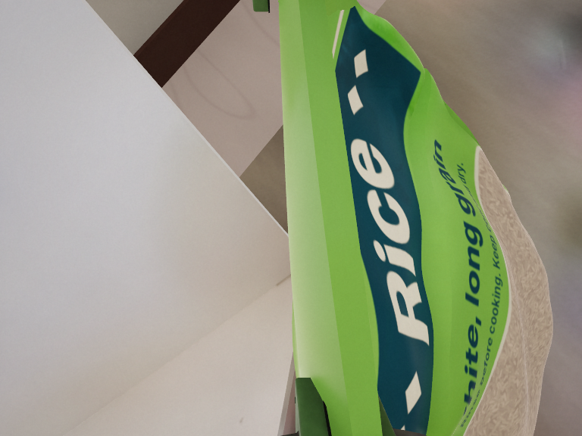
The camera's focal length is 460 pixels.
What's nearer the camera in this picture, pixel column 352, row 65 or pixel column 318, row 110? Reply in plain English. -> The nearer one is pixel column 318, row 110.
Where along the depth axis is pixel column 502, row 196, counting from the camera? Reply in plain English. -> Somewhere near 32.5 cm.
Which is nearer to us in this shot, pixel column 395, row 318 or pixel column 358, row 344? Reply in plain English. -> It's pixel column 358, row 344.
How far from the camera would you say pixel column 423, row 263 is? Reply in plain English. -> 26.9 cm or so.
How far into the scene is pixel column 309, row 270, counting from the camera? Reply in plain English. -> It's about 12.8 cm away.
